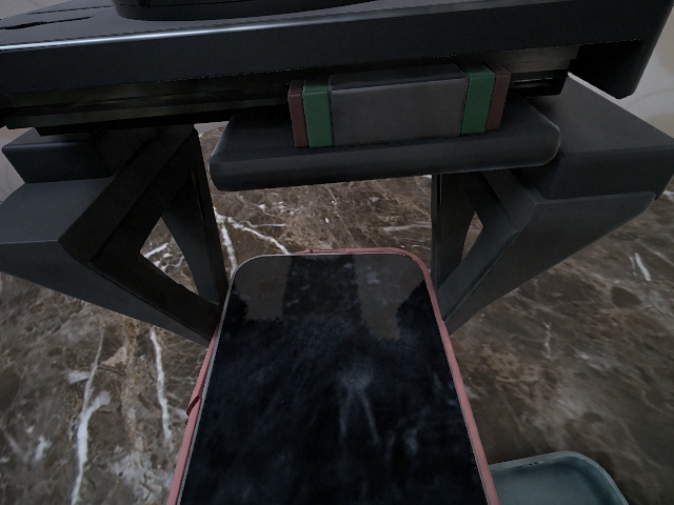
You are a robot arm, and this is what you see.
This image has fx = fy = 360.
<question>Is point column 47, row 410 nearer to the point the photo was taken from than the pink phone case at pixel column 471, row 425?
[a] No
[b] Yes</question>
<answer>[a]</answer>
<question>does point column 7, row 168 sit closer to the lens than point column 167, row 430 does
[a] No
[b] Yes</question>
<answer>[a]</answer>
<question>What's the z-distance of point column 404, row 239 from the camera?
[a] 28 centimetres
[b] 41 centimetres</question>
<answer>[a]</answer>
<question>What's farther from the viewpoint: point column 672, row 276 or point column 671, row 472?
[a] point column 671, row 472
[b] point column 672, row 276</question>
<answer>[b]</answer>
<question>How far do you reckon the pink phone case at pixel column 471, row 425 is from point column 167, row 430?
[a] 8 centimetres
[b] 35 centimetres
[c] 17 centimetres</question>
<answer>[c]</answer>
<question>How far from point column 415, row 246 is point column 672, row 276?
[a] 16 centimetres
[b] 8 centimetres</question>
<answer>[a]</answer>
